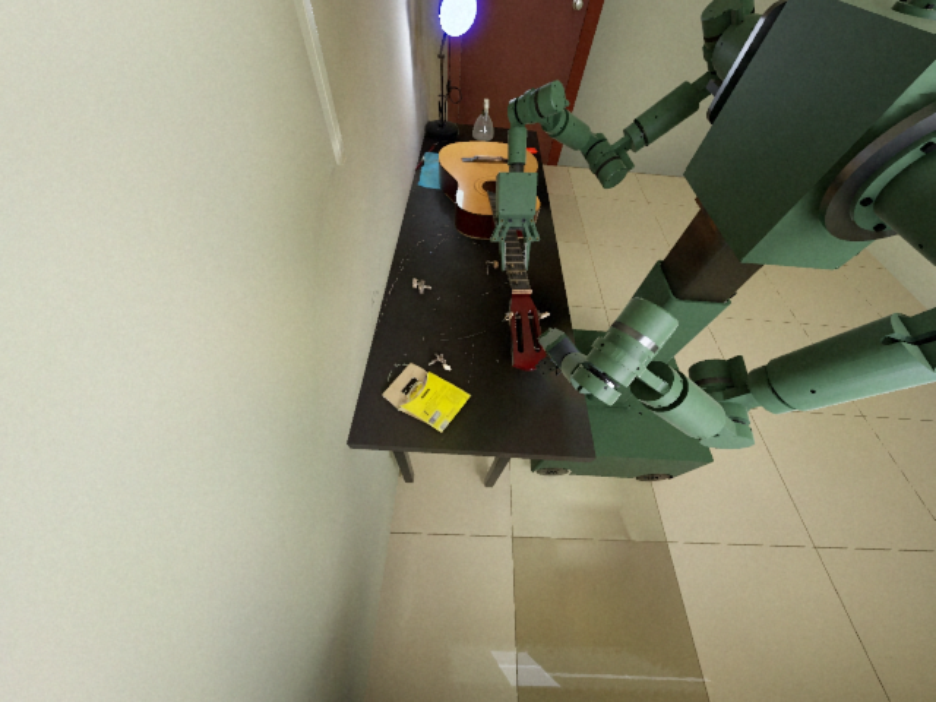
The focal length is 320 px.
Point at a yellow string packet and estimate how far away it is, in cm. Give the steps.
Pixel: (427, 397)
Edges: (395, 380), (456, 413)
Apparent span = sqrt((456 - 395)**2 + (413 - 380)**2) = 69 px
Physical span ~ 15.4 cm
Distance = focal length * physical span / apparent span = 320 * 15.4 / 69 = 71.4 cm
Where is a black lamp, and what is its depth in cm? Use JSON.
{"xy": [462, 13], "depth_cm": 101.3}
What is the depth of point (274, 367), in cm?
37.7
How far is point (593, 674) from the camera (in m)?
1.02
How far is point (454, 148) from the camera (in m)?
1.17
